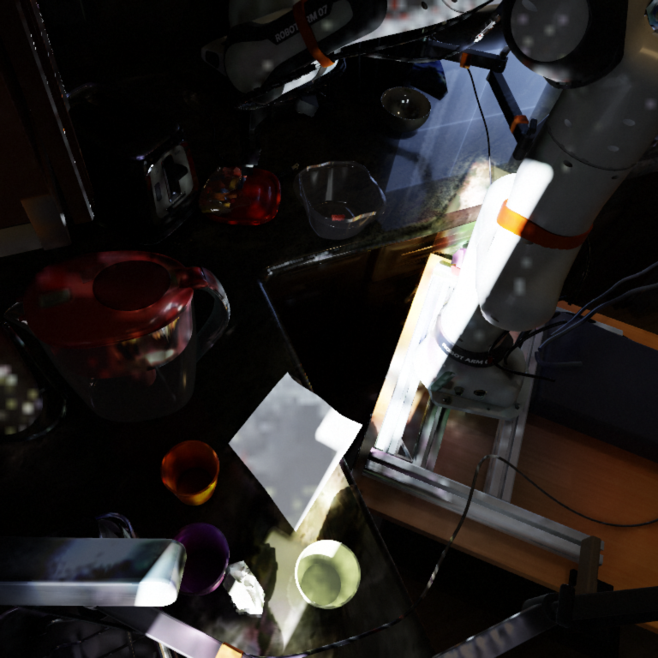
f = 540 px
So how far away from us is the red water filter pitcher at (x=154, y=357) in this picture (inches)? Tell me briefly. The depth is 27.3 inches.
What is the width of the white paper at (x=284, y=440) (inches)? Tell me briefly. That'd be about 6.2 inches.
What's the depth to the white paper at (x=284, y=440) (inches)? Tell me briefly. I'd estimate 33.7 inches.
